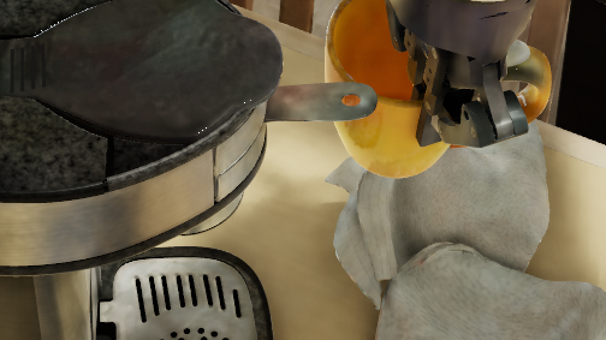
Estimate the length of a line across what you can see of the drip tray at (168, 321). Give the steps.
True size ≈ 8.1 cm
Opposite edges: (113, 299), (249, 299)
Size in the image = 249 - 113 = 136 px
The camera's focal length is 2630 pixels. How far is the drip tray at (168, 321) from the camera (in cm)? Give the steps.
Depth = focal length × true size / size in the image = 2630 × 8.1 / 136 = 156.6 cm
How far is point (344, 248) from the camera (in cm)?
152.2
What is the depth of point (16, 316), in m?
1.330
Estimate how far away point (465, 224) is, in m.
1.542
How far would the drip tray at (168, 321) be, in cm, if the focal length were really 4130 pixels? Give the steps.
Depth = focal length × true size / size in the image = 4130 × 8.1 / 136 = 246.0 cm
